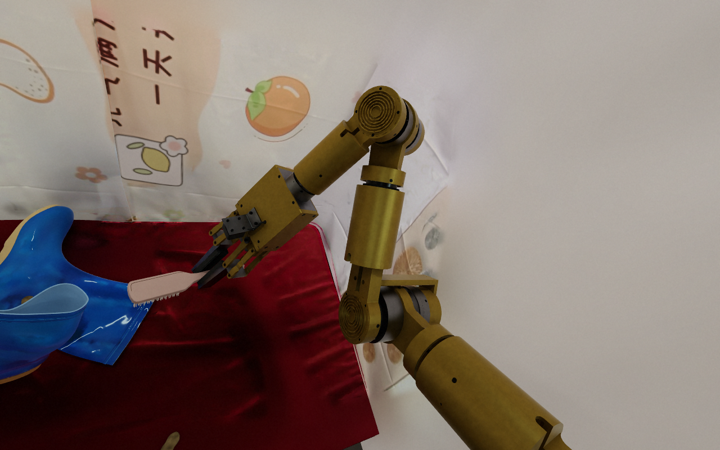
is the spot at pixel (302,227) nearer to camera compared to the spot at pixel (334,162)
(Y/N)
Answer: N
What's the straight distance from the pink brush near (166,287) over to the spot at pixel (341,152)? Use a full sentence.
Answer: The real-world distance between the pink brush near (166,287) and the spot at pixel (341,152) is approximately 33 centimeters.
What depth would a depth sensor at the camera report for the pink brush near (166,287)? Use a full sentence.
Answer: From where the picture was taken, the pink brush near (166,287) is about 47 centimeters away.
